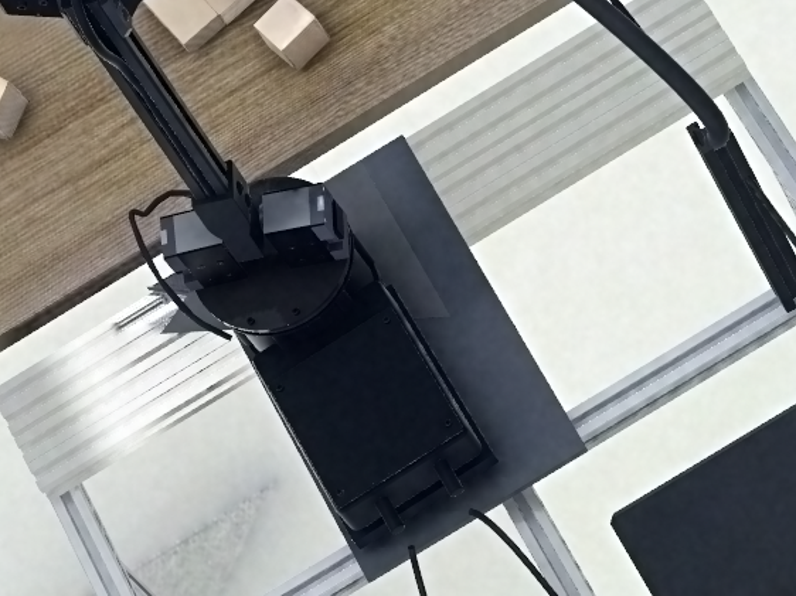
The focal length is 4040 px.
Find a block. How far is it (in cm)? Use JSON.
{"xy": [293, 43], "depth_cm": 251.1}
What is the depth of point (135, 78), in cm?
218.8
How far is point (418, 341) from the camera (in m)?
2.370
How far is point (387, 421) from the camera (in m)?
2.328
